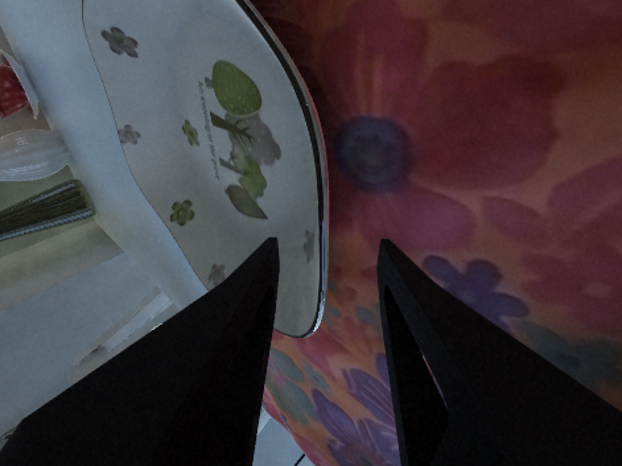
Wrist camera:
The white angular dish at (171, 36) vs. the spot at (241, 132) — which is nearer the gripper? the spot at (241, 132)
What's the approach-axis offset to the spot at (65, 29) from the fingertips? 31.0 centimeters
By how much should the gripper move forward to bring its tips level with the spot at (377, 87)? 2.9 centimeters
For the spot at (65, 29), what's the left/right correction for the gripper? 28.1 centimeters left
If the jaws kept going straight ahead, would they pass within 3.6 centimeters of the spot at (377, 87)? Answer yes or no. no
